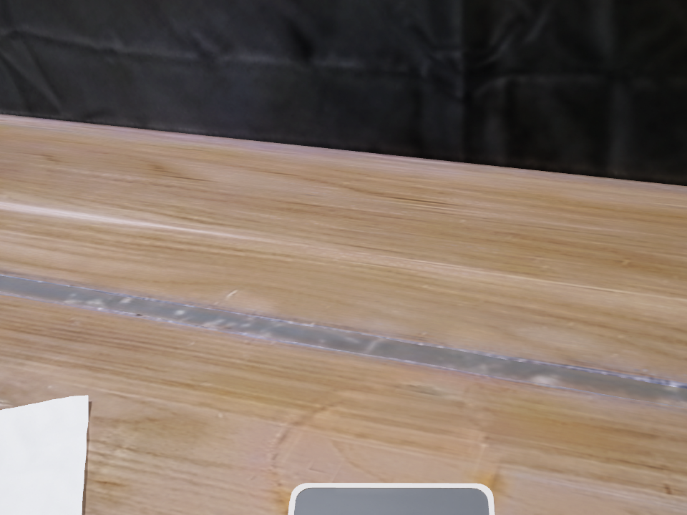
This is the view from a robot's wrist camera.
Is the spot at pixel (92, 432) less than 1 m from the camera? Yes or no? Yes
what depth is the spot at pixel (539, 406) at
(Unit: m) Around 0.429 m
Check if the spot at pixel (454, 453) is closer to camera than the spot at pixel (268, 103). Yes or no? Yes
